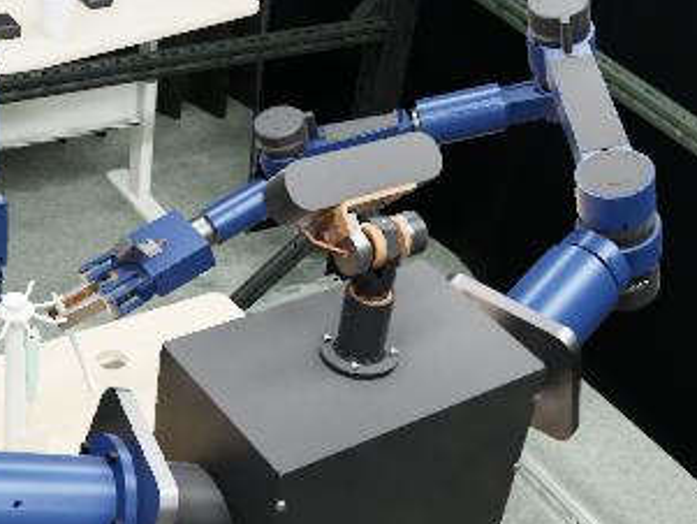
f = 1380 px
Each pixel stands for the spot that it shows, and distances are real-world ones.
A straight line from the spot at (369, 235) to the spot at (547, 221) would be 2.2 metres long.
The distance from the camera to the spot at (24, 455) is 1.1 metres.
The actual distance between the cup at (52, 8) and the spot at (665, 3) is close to 1.2 metres.
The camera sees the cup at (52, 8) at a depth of 2.7 metres.
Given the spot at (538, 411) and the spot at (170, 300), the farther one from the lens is the spot at (170, 300).
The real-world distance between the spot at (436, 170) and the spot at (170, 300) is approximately 2.2 metres.
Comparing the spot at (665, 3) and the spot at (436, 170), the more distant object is the spot at (665, 3).
